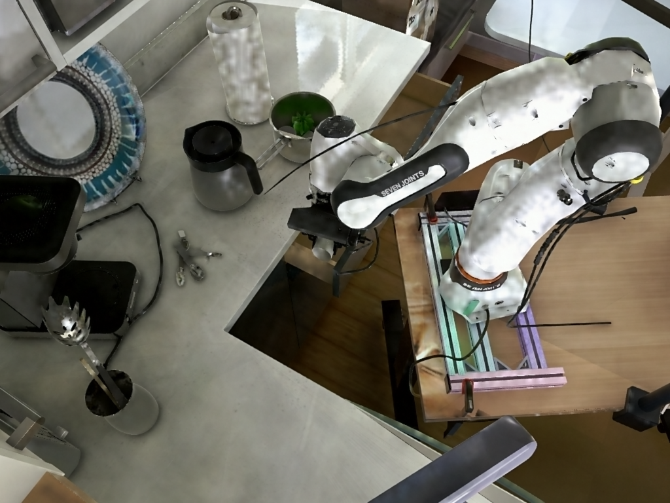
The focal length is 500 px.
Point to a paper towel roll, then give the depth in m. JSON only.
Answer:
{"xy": [240, 91], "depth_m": 1.313}

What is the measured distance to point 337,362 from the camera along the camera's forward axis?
2005 mm

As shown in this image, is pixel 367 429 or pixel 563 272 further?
pixel 563 272

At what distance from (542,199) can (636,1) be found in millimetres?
581

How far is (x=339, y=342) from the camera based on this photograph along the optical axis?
204.8cm

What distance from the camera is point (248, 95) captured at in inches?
52.39

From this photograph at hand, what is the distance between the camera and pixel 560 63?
67.7cm

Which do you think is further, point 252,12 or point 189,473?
point 252,12

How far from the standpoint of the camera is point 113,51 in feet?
4.385

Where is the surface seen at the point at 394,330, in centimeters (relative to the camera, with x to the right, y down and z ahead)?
(23.6, 31.5, 201.4)

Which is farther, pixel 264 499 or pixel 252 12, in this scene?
pixel 252 12

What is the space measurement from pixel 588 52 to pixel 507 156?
6.337ft

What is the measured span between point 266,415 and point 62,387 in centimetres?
42.5

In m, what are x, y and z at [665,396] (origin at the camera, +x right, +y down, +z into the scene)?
(0.702, 0.308, 1.071)

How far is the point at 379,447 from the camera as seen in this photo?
0.978m

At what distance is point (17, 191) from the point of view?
0.860m

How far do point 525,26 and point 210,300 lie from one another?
1611mm

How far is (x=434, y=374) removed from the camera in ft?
4.029
